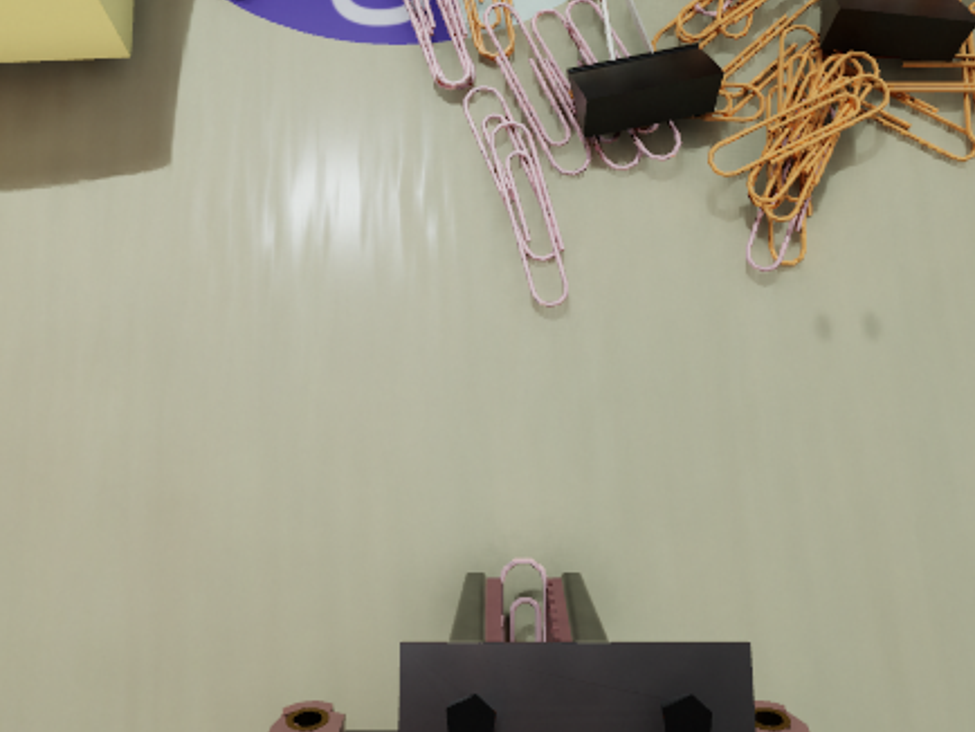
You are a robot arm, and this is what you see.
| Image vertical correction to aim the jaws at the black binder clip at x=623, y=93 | Up |
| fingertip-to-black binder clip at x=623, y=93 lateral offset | Right: 2.3 centimeters |
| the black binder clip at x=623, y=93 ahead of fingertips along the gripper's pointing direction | 4.1 centimeters |
